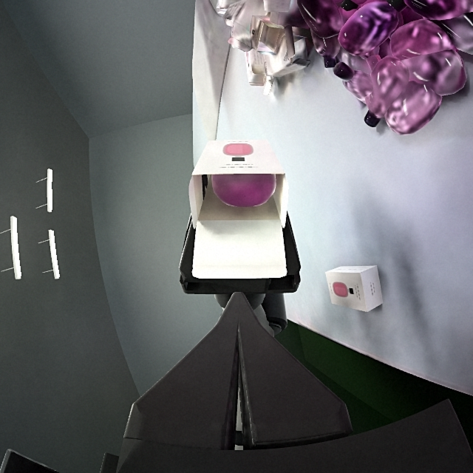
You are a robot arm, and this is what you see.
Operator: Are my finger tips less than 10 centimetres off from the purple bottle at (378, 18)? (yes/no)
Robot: No
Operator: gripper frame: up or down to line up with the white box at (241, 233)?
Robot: Up
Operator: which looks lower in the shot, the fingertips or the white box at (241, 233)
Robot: The fingertips
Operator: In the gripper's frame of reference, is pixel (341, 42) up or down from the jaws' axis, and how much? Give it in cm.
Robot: 15.7 centimetres up
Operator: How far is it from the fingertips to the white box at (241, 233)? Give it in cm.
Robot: Approx. 3.7 centimetres
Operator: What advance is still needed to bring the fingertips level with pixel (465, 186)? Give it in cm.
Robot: Approx. 3.6 centimetres
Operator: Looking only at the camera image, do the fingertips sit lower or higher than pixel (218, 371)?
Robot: Higher
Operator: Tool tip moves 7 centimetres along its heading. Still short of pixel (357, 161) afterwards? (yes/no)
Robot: Yes
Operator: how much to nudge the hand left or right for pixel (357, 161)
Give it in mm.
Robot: 135 millimetres right
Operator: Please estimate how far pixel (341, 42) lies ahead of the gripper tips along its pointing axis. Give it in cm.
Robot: Approx. 11.1 centimetres
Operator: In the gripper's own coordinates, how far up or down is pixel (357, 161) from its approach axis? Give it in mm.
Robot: 44 millimetres up
